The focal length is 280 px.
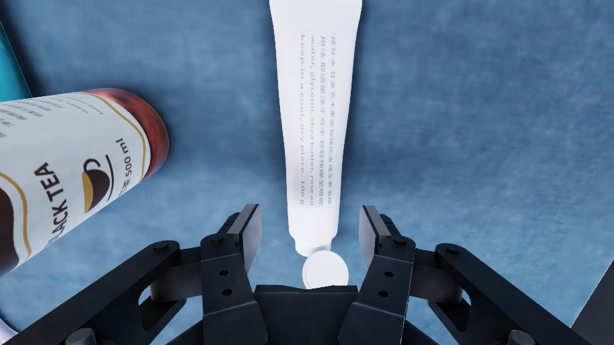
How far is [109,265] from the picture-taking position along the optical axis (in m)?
0.25

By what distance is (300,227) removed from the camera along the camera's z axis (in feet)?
0.63

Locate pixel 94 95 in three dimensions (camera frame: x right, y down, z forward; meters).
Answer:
(-0.120, -0.044, 0.166)

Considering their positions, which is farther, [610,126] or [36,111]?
[610,126]

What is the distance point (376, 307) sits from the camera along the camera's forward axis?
0.220 feet

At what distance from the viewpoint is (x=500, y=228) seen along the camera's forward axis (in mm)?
224

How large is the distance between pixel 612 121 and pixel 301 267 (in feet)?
0.84

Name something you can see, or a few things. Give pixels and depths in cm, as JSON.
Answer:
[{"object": "white tube", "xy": [303, 33], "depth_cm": 16.1}]

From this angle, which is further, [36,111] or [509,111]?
[509,111]

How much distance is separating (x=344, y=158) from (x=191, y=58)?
0.12 meters

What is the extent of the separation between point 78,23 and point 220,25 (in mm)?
87

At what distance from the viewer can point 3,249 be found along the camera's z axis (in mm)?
100

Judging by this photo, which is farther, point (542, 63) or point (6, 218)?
point (542, 63)

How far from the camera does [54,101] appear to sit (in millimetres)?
142

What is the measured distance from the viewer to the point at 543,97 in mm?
185

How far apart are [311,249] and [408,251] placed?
105mm

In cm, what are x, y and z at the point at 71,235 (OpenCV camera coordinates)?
(-19.3, 5.3, 24.1)

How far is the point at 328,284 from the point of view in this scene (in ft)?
0.59
